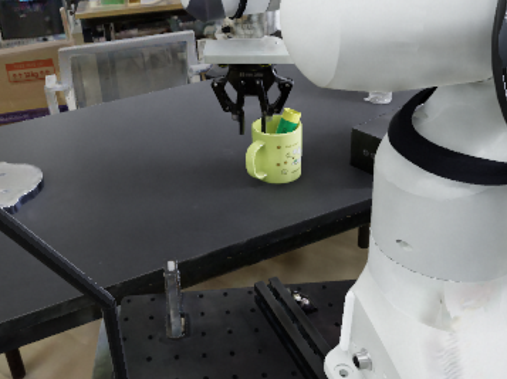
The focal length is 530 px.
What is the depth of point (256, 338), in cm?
58.6
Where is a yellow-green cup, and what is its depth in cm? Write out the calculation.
Position in the image: (276, 165)
Edges: (247, 149), (301, 149)
Apparent size = 301 - 247 = 54 px
Real size: about 9.7 cm
Depth = focal length * real size / apparent size = 530 * 9.7 / 54 = 95.2 cm
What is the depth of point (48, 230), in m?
0.864
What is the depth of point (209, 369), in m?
0.554
